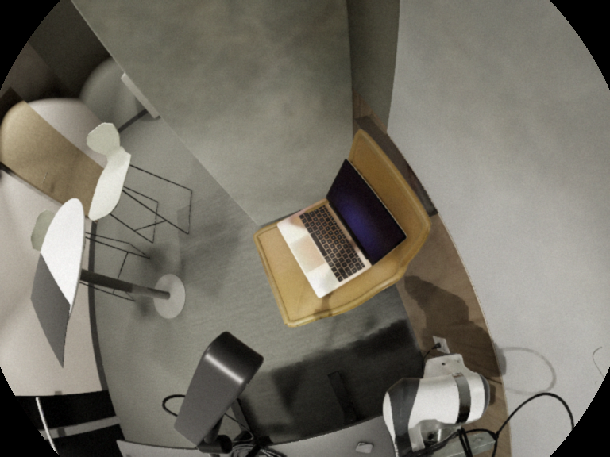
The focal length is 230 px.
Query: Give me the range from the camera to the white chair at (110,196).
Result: 1130 mm
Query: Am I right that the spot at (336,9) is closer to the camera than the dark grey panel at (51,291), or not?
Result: yes
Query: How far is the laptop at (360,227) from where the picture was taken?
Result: 743 mm
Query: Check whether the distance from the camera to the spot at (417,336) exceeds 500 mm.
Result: yes
